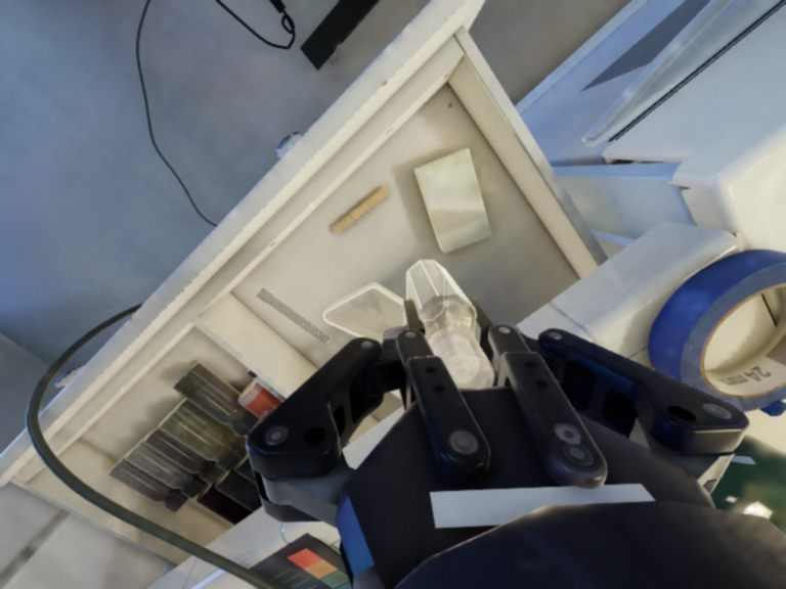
<question>Let's figure out how wide the small box at pixel (457, 201) is. (Unit: cm) Roughly is fine.</question>
<answer>Maybe 6 cm.</answer>
<question>What's the overall length of the small box at pixel (457, 201), in cm? Roughly is fine.</question>
<answer>Estimated 9 cm.</answer>
